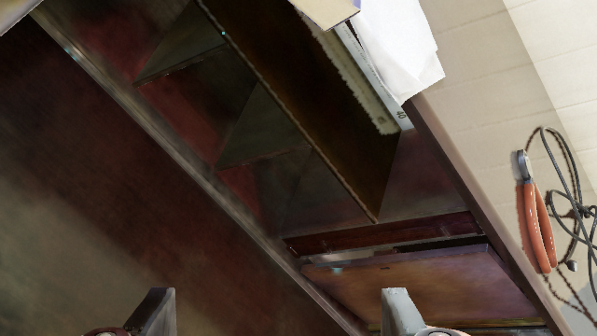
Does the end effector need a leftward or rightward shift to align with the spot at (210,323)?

Left.

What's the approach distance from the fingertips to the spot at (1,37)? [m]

Around 0.303 m.

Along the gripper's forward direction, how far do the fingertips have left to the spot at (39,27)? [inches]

Around 13.1 in.

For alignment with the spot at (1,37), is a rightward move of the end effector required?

No.

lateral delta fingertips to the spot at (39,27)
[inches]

Left by 8.2 in.

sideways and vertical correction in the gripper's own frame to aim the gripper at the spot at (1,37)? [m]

Left by 0.226 m; up by 0.109 m.

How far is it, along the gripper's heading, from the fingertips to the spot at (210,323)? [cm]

Around 38.3 cm.

